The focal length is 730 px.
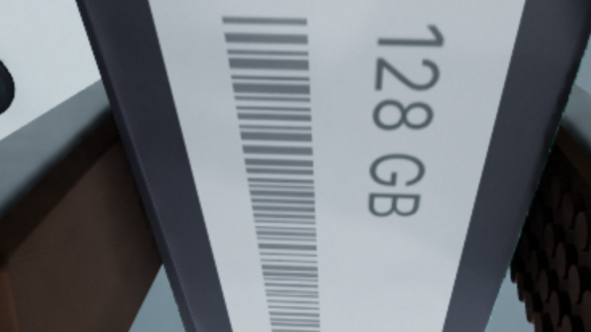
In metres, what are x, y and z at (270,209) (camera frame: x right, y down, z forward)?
(-0.002, 0.004, 0.071)

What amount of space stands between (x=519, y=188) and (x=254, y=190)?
0.025 m

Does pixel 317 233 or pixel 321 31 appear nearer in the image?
pixel 321 31

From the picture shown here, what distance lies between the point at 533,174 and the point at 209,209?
3.1cm

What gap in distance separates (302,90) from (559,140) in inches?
1.04

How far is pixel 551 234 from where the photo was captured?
0.065m

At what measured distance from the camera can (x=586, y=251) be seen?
5.6 cm

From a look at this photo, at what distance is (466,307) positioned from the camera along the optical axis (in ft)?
0.275

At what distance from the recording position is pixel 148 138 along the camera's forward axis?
0.064 metres

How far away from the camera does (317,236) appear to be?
2.93 inches

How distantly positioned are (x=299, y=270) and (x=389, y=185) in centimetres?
1.8

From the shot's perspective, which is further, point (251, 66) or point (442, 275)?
point (442, 275)

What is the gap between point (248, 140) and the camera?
6.4 cm

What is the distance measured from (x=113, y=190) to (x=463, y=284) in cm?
3.9

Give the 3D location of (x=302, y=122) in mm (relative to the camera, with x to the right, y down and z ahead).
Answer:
(1, -4, 61)

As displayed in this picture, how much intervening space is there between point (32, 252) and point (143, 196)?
2.4 cm

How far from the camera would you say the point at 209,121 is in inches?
2.44

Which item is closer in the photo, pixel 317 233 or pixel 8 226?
pixel 8 226

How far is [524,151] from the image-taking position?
6.2 centimetres

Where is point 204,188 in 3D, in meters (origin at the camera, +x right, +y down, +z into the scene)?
(-0.009, 0.002, 0.070)

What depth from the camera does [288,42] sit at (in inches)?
2.15
